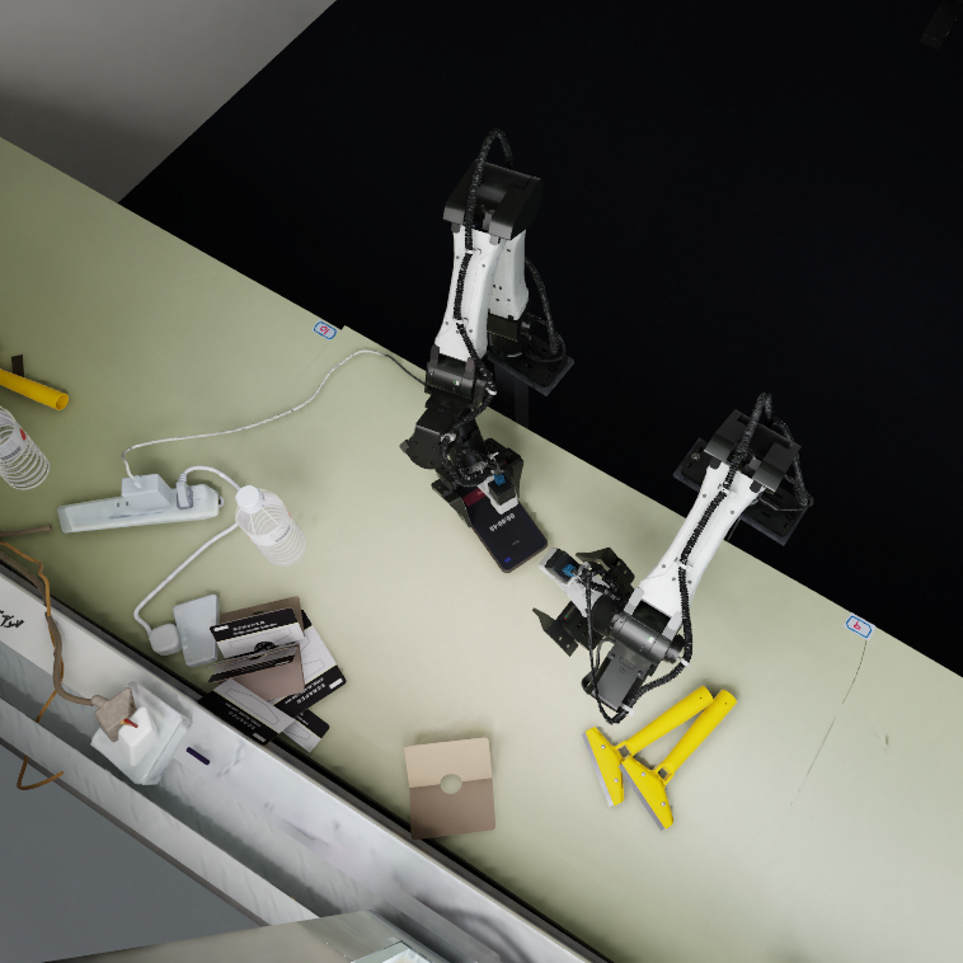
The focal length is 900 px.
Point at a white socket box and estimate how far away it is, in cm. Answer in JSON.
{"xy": [165, 723], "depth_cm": 108.9}
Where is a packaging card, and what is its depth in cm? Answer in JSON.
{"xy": [327, 681], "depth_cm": 129.6}
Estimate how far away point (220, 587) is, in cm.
134.8
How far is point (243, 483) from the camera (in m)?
1.419
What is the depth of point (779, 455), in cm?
102.8
